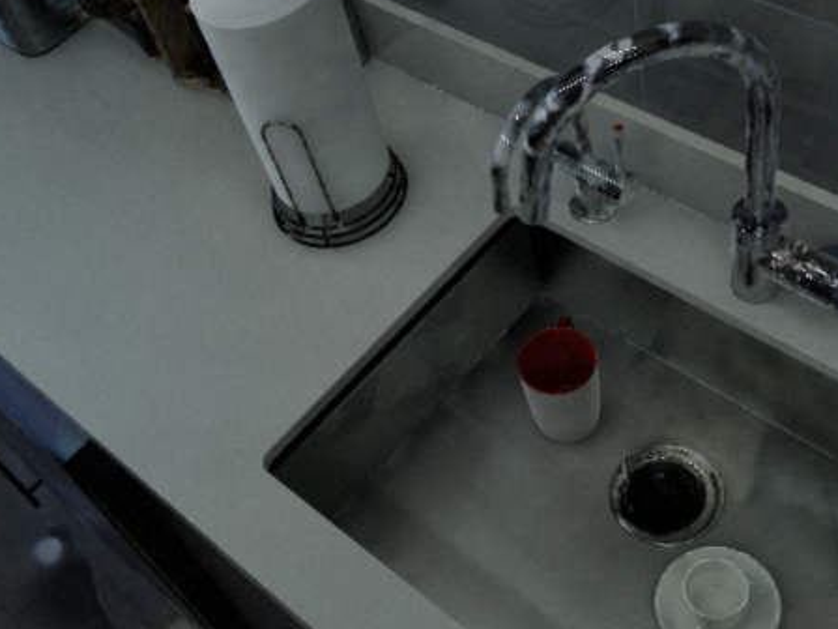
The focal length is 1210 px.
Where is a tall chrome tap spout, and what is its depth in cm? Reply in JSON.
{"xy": [638, 49], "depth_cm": 94.1}
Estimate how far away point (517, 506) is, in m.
1.321
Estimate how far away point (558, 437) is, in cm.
135.2
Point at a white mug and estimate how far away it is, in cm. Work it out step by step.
Location: (556, 410)
Opposite edges: (545, 329), (582, 437)
Size in pixels = √((582 − 545)² + (437 − 329)²) = 114 px
Real size ≈ 13.3 cm
Distance from the camera = focal length × real size ÷ size in pixels = 1210 × 13.3 ÷ 114 = 141.2 cm
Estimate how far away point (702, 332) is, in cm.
129.4
